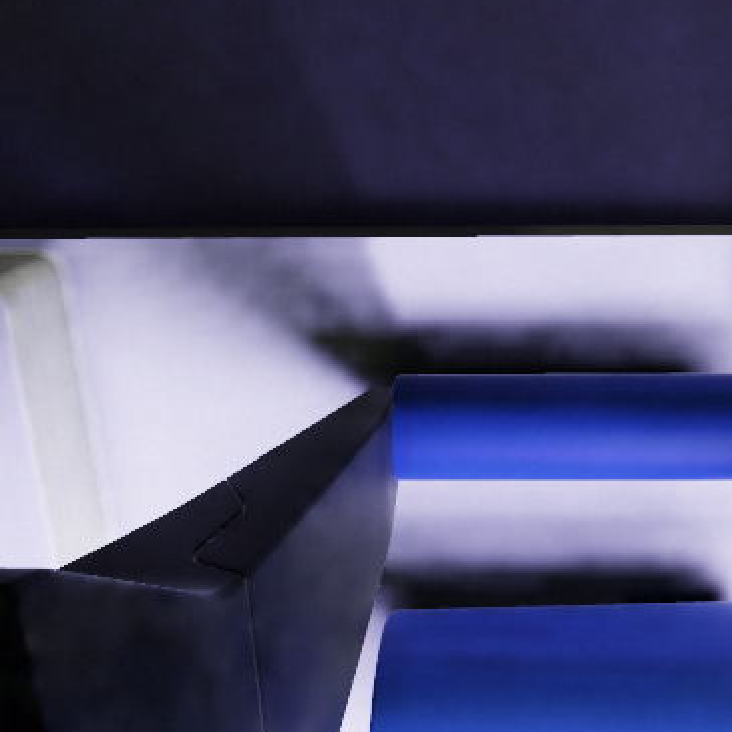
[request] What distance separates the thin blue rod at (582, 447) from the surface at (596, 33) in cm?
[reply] I get 5.7 cm.
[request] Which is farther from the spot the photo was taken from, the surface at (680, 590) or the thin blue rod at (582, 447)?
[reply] It would be the surface at (680, 590).
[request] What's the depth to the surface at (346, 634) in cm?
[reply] Its depth is about 8.6 cm.
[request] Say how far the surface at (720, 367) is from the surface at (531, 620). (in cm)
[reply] roughly 4.8 cm
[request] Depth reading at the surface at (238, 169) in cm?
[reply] 11.2 cm from the camera.
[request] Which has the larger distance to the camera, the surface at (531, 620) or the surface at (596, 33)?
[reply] The surface at (531, 620) is the farther one.
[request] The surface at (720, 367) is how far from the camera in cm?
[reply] That's 10.6 cm.
